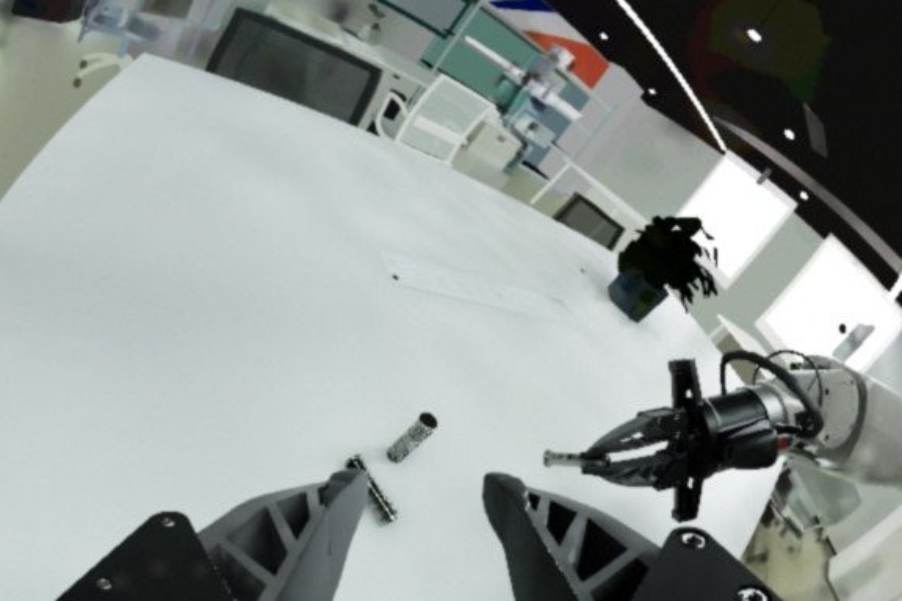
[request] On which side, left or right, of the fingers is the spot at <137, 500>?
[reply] left
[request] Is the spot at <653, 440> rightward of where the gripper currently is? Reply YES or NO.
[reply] YES
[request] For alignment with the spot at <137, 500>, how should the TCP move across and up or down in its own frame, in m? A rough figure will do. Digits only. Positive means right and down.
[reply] [-0.18, 0.07]
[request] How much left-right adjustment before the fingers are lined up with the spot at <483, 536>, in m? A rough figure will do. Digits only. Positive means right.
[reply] 0.04
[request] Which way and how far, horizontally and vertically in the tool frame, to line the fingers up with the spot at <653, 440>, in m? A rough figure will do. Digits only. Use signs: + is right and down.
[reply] [0.18, 0.07]
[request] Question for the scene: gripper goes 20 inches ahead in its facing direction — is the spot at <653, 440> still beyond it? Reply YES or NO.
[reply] NO
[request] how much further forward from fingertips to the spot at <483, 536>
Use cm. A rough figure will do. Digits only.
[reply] 21
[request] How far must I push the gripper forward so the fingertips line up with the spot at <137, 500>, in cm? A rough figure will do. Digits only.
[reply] 8
